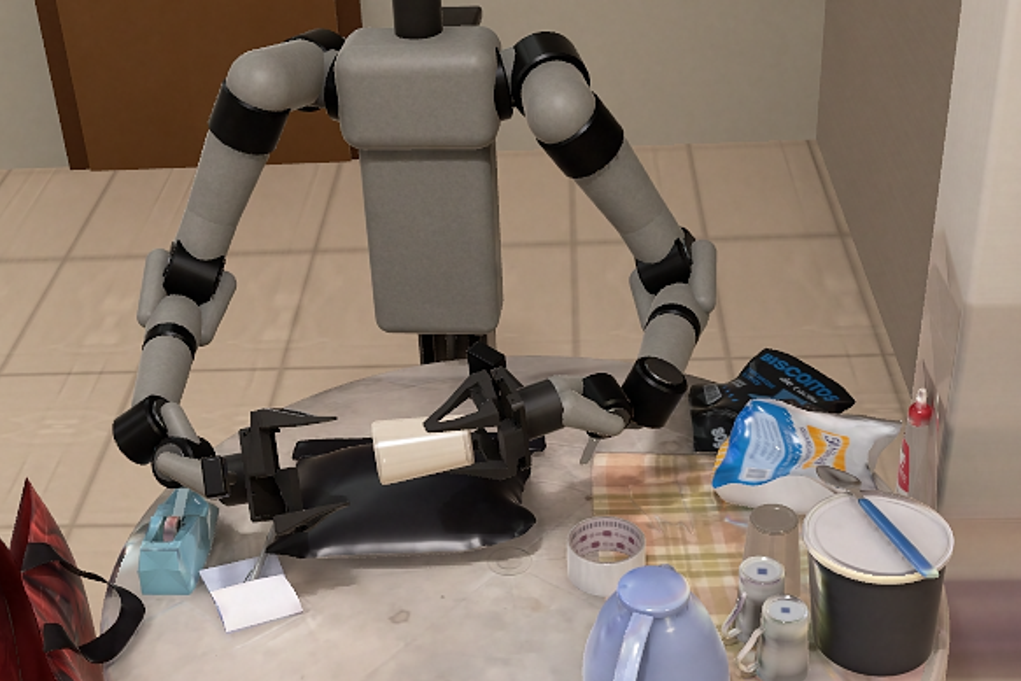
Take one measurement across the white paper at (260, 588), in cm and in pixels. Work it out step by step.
True span ~ 8.6 cm
Edge pixels: (213, 602), (288, 581)
Span in pixels = sqrt((288 - 213)**2 + (602 - 581)**2) = 78 px
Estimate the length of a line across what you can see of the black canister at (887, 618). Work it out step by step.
True span ~ 12.4 cm
Edge pixels: (811, 609), (936, 624)
Span in pixels = sqrt((936 - 811)**2 + (624 - 609)**2) = 126 px
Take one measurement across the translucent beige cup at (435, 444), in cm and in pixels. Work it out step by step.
True span ~ 10.1 cm
Edge pixels: (374, 453), (471, 439)
Span in pixels = sqrt((471 - 374)**2 + (453 - 439)**2) = 98 px
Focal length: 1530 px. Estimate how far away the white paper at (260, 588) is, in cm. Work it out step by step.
Distance = focal length * true span / span in pixels = 1530 * 8.6 / 78 = 168.7 cm
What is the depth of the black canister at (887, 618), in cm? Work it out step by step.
Distance = focal length * true span / span in pixels = 1530 * 12.4 / 126 = 150.6 cm
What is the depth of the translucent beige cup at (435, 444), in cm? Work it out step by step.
Distance = focal length * true span / span in pixels = 1530 * 10.1 / 98 = 157.7 cm
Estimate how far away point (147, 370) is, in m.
1.781
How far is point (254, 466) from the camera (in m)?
1.628
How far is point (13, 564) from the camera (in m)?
1.842
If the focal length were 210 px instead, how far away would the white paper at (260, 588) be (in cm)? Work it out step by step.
Distance = focal length * true span / span in pixels = 210 * 8.6 / 78 = 23.2 cm
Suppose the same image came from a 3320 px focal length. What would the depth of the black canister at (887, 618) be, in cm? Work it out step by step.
Distance = focal length * true span / span in pixels = 3320 * 12.4 / 126 = 326.7 cm
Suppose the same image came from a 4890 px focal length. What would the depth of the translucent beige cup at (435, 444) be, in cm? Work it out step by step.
Distance = focal length * true span / span in pixels = 4890 * 10.1 / 98 = 504.0 cm
